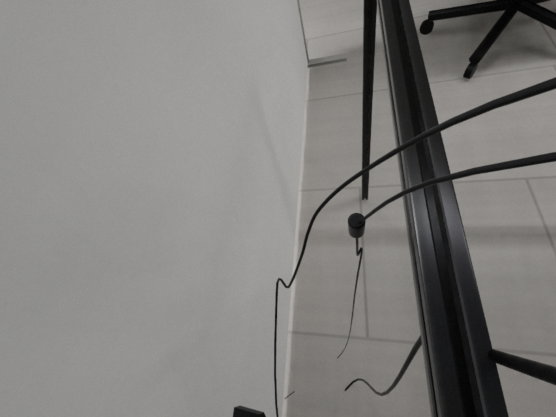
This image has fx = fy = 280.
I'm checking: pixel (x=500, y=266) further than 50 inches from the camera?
No

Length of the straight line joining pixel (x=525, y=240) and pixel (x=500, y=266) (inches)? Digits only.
4.4

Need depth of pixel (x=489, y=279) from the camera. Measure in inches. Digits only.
29.9

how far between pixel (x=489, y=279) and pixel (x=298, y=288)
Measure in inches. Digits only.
20.9

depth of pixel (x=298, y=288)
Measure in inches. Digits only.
34.8

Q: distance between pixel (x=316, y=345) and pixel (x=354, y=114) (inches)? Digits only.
35.9

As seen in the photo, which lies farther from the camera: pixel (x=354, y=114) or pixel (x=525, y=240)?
pixel (x=354, y=114)

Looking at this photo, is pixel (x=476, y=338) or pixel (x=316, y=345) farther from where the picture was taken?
pixel (x=316, y=345)

